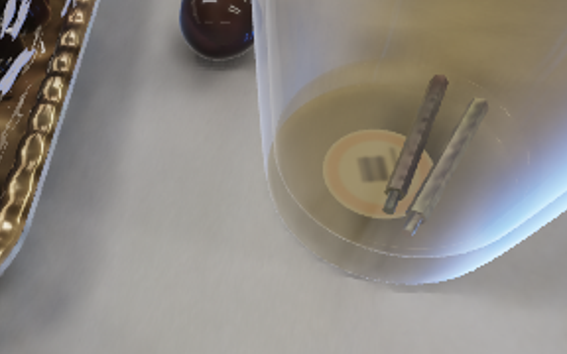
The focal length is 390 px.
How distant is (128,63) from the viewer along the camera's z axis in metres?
0.148

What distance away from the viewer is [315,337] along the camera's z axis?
0.296ft

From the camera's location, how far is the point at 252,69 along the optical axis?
147 mm

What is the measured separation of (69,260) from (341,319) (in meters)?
0.074

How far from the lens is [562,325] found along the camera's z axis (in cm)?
9.4

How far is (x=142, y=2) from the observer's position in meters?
0.170

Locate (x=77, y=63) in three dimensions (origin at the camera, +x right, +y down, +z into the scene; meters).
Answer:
(-0.060, -0.031, 0.113)

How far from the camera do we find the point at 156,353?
0.086 meters

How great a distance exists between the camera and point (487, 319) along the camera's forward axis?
95mm

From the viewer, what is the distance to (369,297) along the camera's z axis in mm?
97

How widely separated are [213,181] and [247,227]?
0.062 feet

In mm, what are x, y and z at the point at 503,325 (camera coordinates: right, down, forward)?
(53, 37, 94)

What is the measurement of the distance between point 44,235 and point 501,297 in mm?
124

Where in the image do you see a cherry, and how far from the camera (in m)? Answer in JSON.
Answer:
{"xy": [215, 20], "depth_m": 0.134}

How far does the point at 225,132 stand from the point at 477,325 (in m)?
0.090
